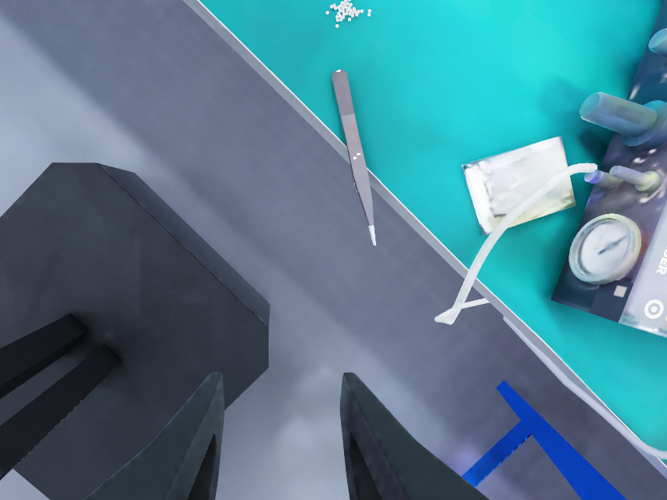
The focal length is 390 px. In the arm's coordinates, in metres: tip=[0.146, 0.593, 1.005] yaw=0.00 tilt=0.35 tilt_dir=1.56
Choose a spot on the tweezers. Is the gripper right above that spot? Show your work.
Tweezers: pixel (348, 111)
Spot straight below the gripper: (278, 227)
Gap right in the image ~ 0.046 m
Gap up in the image ~ 0.115 m
Image right, in the arm's axes = (cos(yaw), sin(yaw)) = (cos(0.00), sin(0.00)) = (1.000, 0.000)
Image up, in the arm's axes = (-sin(yaw), cos(yaw)) = (0.000, 1.000)
Move = gap right * image right + gap up * image up = 0.046 * (1.000, 0.000) + 0.115 * (0.000, 1.000) = (0.046, 0.115) m
Goal = tip + move = (0.146, 0.593) + (0.046, 0.115) = (0.192, 0.708) m
Length of the move = sqrt(0.046**2 + 0.115**2) = 0.124 m
Lined up (within 0.02 m)? 0.124 >= 0.02, so no
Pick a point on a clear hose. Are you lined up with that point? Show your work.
Clear hose: pixel (512, 216)
Spot straight below the gripper: (278, 227)
Gap right in the image ~ 0.152 m
Gap up in the image ~ 0.046 m
Image right, in the arm's axes = (cos(yaw), sin(yaw)) = (cos(0.00), sin(0.00)) = (1.000, 0.000)
Image up, in the arm's axes = (-sin(yaw), cos(yaw)) = (0.000, 1.000)
Move = gap right * image right + gap up * image up = 0.152 * (1.000, 0.000) + 0.046 * (0.000, 1.000) = (0.152, 0.046) m
Goal = tip + move = (0.146, 0.593) + (0.152, 0.046) = (0.298, 0.639) m
Length of the move = sqrt(0.152**2 + 0.046**2) = 0.159 m
Lined up (within 0.02 m)? 0.159 >= 0.02, so no
